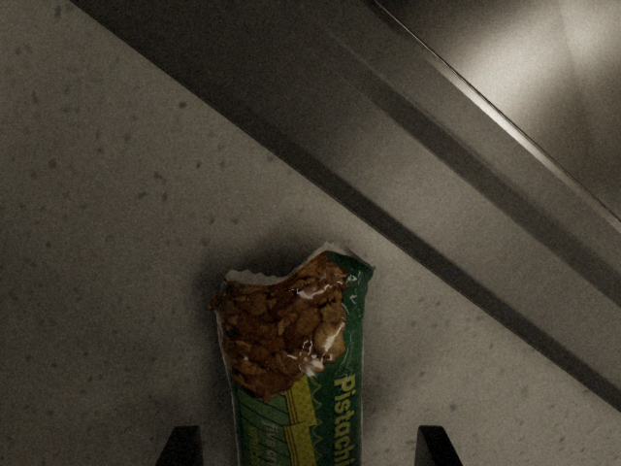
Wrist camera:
Seen from the camera, the spot at pixel (21,118) lies at a depth of 90 mm.
Seen from the camera, the spot at pixel (336,107) lies at a depth of 87 mm.
Seen from the camera, the spot at pixel (240,72) lies at a depth of 84 mm.
